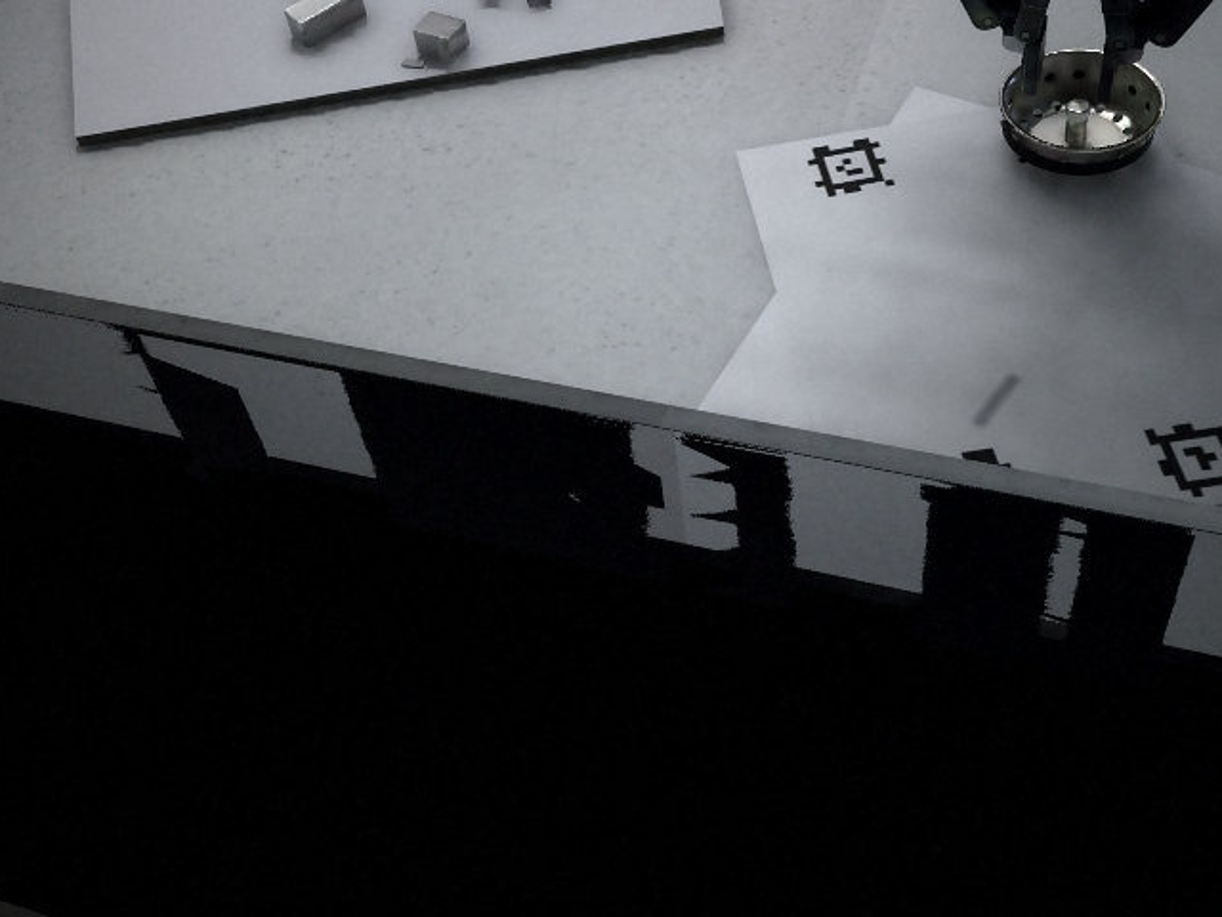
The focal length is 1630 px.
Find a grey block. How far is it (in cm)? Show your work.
Position in the image: (445, 42)
Edge pixels: (412, 28), (469, 44)
Span in the image = sqrt((469 - 412)^2 + (44 - 28)^2) = 59 px
Real span ≈ 3.4 cm
Distance from the camera = focal length * real span / span in the image = 1630 * 3.4 / 59 = 93.9 cm
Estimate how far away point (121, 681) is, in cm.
108.1
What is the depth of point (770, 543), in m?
0.676
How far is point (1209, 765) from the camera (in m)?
0.719
